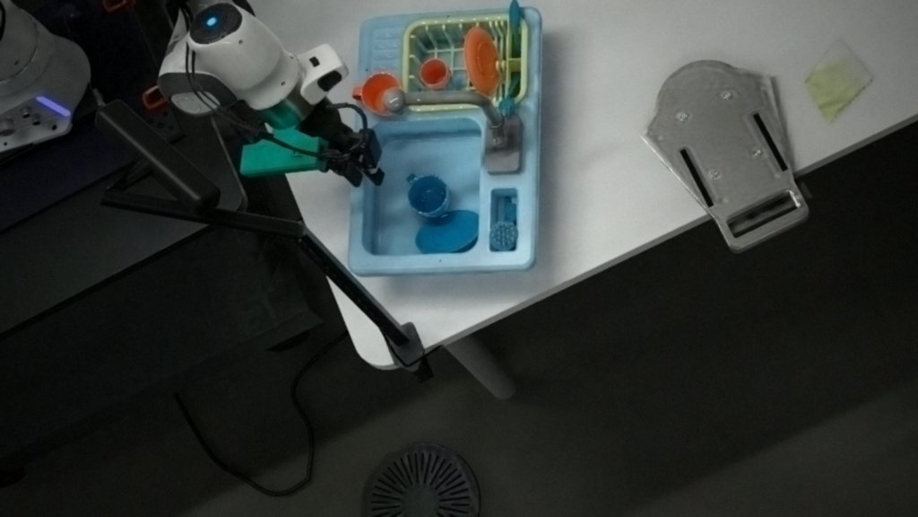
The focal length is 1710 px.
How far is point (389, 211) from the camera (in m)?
2.47
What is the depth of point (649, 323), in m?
3.06
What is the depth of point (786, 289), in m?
3.02
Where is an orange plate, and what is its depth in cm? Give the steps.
Pixel: (486, 77)
Edge pixels: (475, 27), (489, 95)
Apparent size = √((489 - 475)² + (95 - 27)²) = 69 px
True size ≈ 9.9 cm
Depth = focal length × true size / apparent size = 1710 × 9.9 / 69 = 245.3 cm
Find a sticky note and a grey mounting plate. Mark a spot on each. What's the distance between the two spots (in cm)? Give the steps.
Sticky note: pixel (835, 83), depth ≈ 241.2 cm
Grey mounting plate: pixel (717, 132), depth ≈ 241.2 cm
Difference across the image ≈ 18.0 cm
Depth difference = 241.2 - 241.2 = 0.0 cm
Total distance = √(difference across the image² + depth difference²) = √(18.0² + 0.0²) = 18.0 cm
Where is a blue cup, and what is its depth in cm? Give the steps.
Pixel: (427, 193)
Edge pixels: (408, 195), (449, 195)
Apparent size = 449 - 408 = 41 px
True size ≈ 6.1 cm
Depth = focal length × true size / apparent size = 1710 × 6.1 / 41 = 254.4 cm
